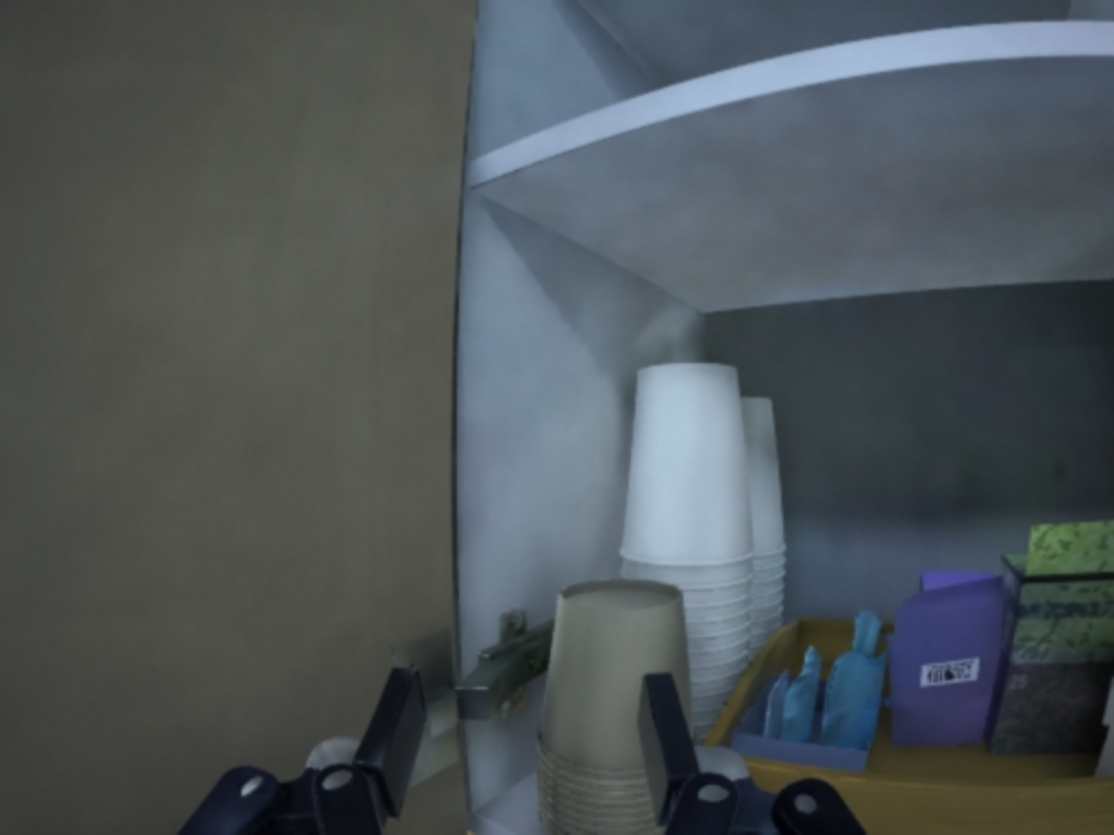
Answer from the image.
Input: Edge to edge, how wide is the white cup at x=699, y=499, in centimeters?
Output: around 6.4 centimeters
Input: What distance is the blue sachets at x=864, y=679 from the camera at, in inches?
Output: around 8.9 inches
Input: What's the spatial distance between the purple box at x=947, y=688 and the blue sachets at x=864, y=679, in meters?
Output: around 0.051 meters
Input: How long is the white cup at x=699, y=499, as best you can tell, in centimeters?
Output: around 10.6 centimeters
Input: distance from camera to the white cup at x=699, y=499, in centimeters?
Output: around 27.0 centimeters
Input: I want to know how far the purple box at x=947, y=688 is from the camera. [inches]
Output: around 8.3 inches
